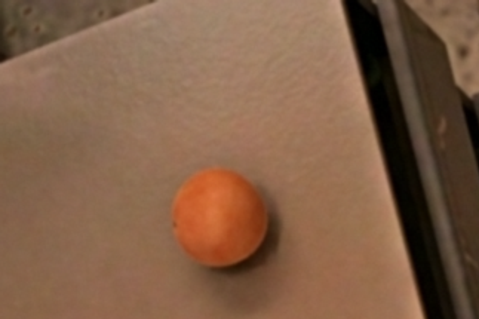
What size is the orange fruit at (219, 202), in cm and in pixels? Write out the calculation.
True size ~ 8.0 cm
Edges: (219, 168), (219, 265)
Size in pixels = 265 - 168 = 97 px
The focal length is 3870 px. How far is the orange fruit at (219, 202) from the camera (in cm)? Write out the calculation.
Depth = focal length * true size / size in pixels = 3870 * 8.0 / 97 = 319.2 cm
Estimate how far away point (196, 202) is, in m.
3.157
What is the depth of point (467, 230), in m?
3.352
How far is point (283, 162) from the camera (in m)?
3.233
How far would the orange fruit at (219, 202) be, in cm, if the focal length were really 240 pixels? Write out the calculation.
Depth = focal length * true size / size in pixels = 240 * 8.0 / 97 = 19.8 cm
